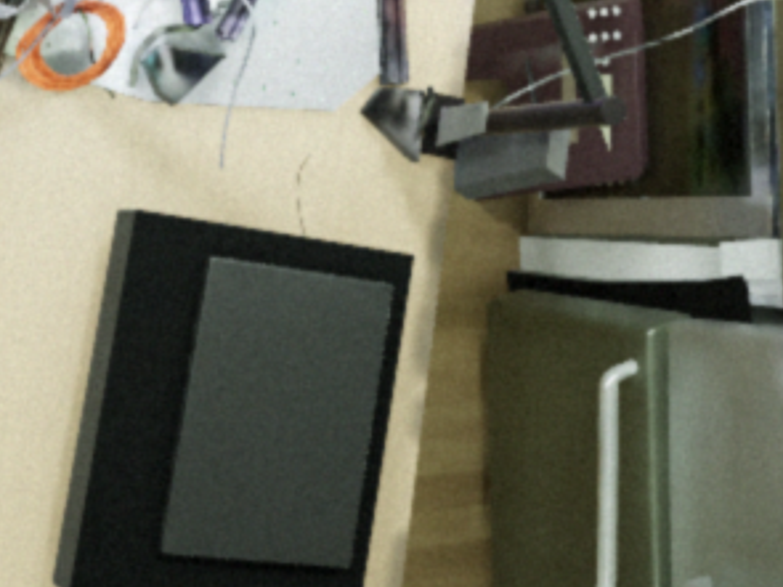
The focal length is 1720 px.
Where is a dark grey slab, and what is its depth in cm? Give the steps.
Pixel: (229, 484)
Edge pixels: (253, 559), (298, 268)
Size in the image = √((298 − 253)² + (559 − 268)²) = 294 px
Physical size ≈ 34.0 cm
Distance from the camera = focal length × physical size / size in the image = 1720 × 34.0 / 294 = 198.9 cm
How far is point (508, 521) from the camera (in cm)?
307.6
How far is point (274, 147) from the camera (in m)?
2.15
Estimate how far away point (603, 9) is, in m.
2.88
